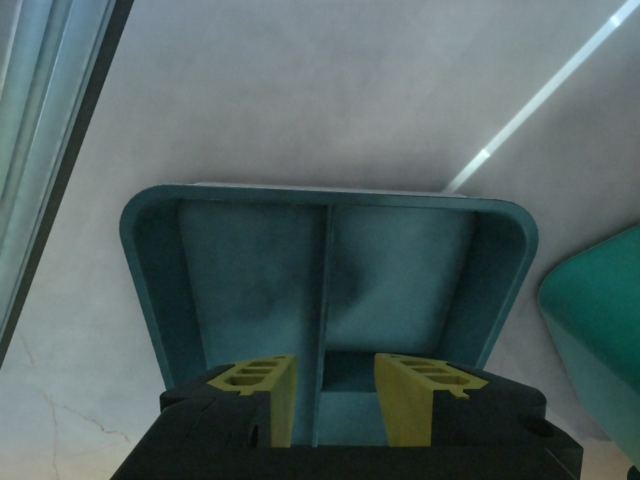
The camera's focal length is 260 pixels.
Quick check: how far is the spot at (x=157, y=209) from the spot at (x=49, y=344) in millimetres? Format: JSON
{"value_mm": 137}
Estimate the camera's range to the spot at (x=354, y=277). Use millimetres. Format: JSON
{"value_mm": 138}
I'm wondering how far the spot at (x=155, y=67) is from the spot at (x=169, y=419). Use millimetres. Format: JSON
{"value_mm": 116}
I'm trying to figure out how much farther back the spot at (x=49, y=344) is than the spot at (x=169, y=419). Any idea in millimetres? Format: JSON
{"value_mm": 110}
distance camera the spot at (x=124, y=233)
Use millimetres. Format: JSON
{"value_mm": 94}
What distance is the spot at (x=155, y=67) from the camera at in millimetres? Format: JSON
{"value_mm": 99}
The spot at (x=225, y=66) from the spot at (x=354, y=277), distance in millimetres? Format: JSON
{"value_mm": 108}
